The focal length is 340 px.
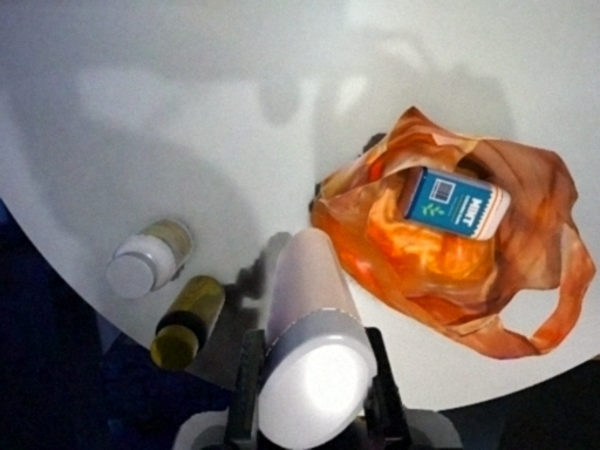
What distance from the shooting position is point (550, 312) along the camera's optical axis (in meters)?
0.418

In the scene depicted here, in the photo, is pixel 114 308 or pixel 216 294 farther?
pixel 114 308

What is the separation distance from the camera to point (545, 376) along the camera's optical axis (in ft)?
1.463

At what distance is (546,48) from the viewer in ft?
1.095

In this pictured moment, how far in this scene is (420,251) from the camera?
39.0 cm

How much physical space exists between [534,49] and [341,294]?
362 millimetres

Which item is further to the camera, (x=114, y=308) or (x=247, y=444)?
(x=114, y=308)

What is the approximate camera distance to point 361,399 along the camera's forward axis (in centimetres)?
9.6

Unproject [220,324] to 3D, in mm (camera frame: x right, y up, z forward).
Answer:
(-98, -122, 421)

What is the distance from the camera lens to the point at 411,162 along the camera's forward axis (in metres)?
0.239

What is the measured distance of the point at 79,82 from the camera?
34.1cm

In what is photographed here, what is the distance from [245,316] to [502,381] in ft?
1.138

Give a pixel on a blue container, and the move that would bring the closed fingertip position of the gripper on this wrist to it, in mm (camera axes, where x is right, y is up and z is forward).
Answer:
(422, 200), offset (115, 66, 212)

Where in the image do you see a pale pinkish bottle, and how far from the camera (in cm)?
(301, 271), 14.4 cm

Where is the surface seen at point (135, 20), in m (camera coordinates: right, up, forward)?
(-0.157, 0.195, 0.325)

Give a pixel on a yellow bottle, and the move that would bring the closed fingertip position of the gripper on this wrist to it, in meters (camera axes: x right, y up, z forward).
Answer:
(198,313), offset (-0.102, -0.043, 0.210)

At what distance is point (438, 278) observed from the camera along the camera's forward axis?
396 mm

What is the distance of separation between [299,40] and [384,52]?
0.085 m

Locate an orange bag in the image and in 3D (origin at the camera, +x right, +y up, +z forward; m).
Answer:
(431, 272), at (0.153, -0.055, 0.395)

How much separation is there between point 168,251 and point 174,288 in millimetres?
103

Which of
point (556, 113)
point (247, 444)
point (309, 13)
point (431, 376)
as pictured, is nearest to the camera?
point (247, 444)
